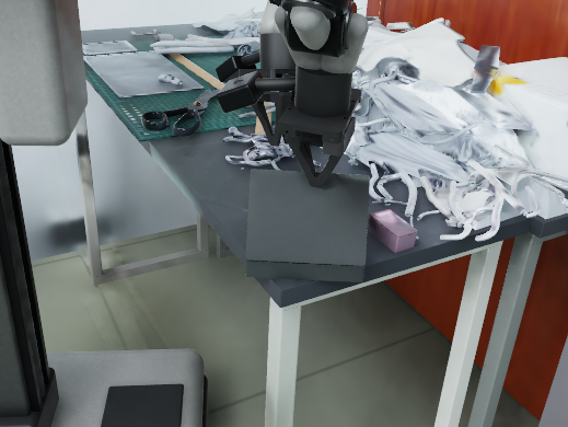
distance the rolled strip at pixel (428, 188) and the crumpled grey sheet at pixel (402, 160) Just about 6.8 centimeters.
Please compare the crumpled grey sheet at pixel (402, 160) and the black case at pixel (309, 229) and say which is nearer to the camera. Looks like the black case.
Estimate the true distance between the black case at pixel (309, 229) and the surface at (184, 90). Somewhere around 64.7 centimeters.
